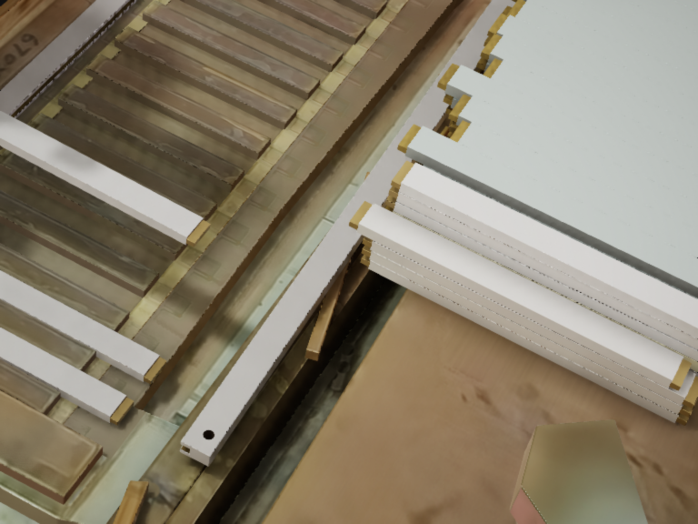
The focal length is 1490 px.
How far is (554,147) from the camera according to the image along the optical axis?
1.028 metres

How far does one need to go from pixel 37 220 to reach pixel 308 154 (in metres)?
0.251

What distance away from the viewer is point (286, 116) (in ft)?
4.367

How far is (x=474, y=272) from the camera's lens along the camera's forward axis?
981 mm

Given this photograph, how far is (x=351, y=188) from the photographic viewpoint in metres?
1.331

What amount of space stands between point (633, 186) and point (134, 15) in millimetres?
579

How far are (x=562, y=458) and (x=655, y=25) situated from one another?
393 mm

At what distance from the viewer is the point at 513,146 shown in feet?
3.353

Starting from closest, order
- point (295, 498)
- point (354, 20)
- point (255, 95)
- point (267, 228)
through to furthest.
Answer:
point (295, 498) < point (267, 228) < point (255, 95) < point (354, 20)

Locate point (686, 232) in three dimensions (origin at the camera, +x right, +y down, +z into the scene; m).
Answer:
(0.226, -0.020, 0.996)

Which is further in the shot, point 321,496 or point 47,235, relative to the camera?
point 47,235

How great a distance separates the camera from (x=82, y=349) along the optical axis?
113.8 centimetres

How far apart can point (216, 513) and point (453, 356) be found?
0.213 m

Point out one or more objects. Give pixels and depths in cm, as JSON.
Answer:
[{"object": "white side rail", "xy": [84, 35], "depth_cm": 135.1}, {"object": "white slat", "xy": [24, 137], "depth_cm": 110.0}]

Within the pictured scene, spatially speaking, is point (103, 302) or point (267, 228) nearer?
point (103, 302)

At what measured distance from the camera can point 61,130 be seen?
4.193ft

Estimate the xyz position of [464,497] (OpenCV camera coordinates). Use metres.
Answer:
(0.071, 0.144, 0.914)

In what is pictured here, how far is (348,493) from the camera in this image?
903 millimetres
